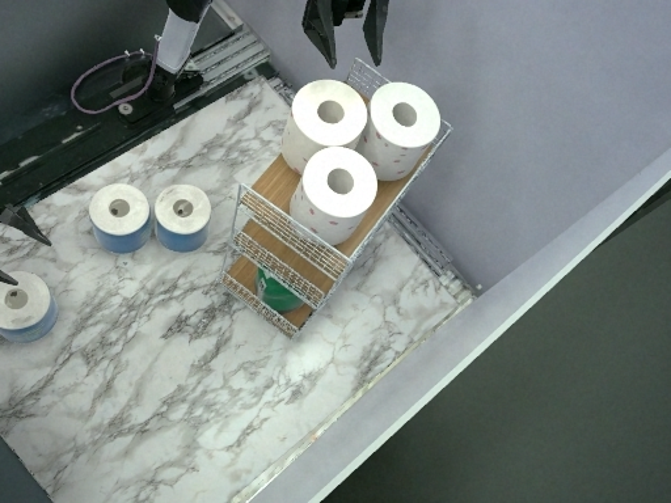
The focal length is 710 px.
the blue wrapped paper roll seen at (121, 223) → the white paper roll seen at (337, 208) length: 0.55 m
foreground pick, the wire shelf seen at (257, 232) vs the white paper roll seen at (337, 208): the white paper roll
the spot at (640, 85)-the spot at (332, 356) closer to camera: the spot at (640, 85)
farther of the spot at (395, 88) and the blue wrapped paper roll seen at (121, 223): the blue wrapped paper roll seen at (121, 223)
